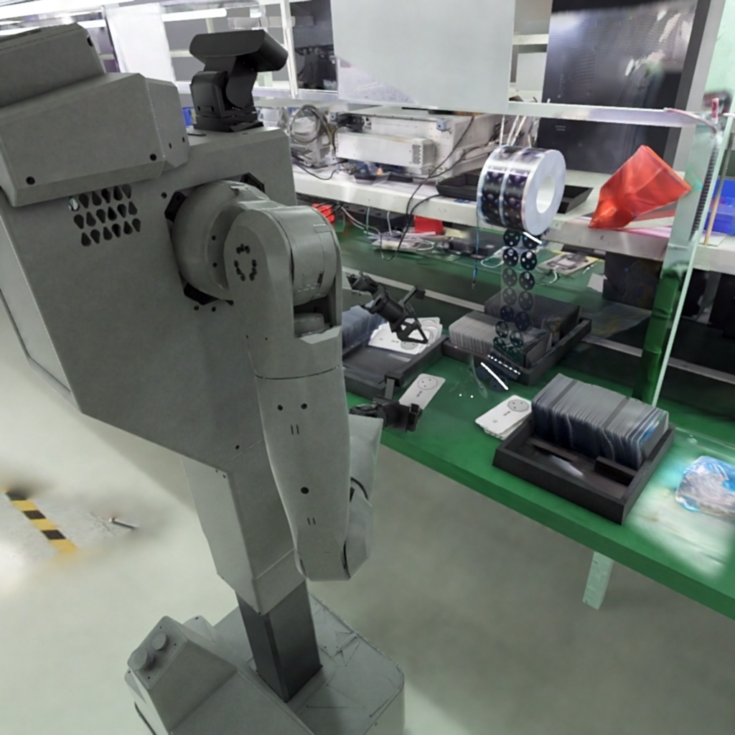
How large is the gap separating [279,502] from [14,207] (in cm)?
64.7

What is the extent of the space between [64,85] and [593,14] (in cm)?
153.7

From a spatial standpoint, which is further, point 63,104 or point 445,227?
point 445,227

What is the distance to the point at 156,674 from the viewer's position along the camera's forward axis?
3.312 feet

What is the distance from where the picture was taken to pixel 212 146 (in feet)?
2.31

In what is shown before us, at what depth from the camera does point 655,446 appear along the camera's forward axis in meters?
1.24

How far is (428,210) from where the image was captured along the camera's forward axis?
1563mm

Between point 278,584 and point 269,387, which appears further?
point 278,584

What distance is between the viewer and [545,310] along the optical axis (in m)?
1.76

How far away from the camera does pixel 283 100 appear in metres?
2.17

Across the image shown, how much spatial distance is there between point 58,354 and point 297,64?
1.87 m

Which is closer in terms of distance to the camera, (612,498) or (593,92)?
(612,498)

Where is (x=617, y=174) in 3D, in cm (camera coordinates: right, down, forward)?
(55.3, -42.8, 122.1)

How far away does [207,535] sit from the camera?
1.13 m

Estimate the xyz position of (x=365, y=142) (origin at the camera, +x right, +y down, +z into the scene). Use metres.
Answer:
(-0.006, -0.696, 1.708)

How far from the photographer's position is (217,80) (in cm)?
74.0

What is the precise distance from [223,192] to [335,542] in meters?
0.48
